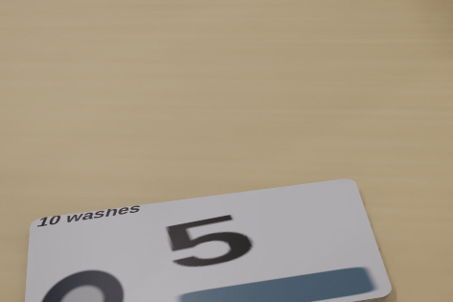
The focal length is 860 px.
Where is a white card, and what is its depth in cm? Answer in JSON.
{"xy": [311, 261], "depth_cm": 20.2}
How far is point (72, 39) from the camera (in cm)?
32.7
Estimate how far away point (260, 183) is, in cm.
23.5
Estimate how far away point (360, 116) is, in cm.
26.2
